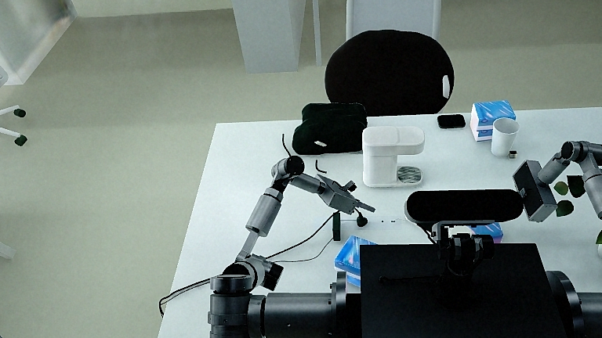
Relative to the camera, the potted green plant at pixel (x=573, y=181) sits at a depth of 1.32 metres.
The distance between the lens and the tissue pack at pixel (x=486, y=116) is 1.77 metres.
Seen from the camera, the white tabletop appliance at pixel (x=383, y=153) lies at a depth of 1.60 metres.
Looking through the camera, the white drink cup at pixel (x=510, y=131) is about 1.76 metres away.
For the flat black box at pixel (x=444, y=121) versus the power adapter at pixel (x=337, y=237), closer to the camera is the power adapter.
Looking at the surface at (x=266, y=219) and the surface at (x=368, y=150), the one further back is the surface at (x=368, y=150).
